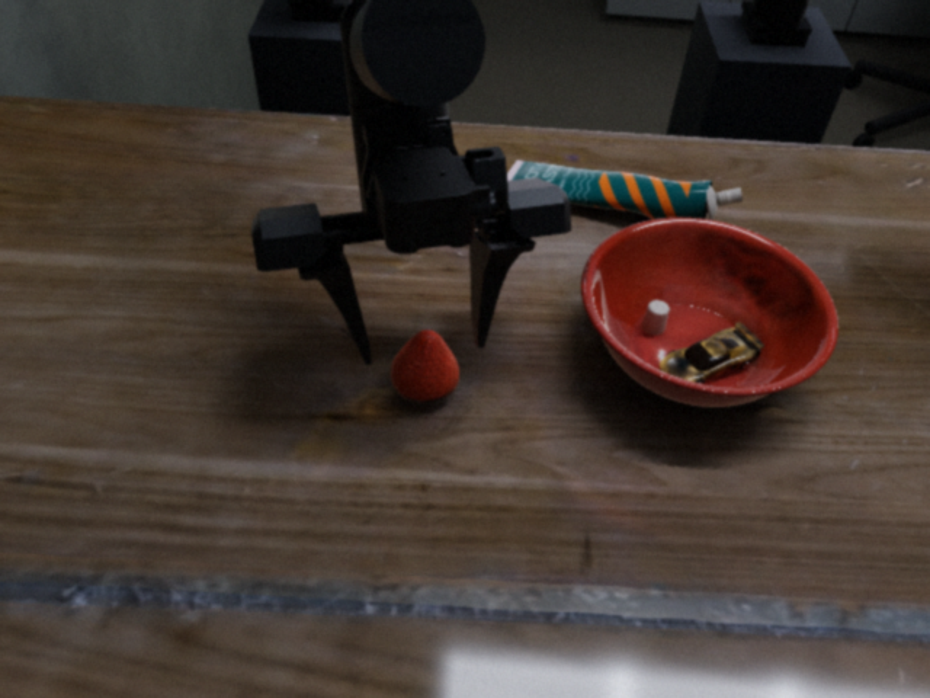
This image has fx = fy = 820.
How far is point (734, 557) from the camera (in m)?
0.465
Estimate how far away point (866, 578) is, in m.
0.459
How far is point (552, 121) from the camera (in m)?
2.371
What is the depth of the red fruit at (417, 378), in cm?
53.9
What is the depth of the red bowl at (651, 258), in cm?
53.3
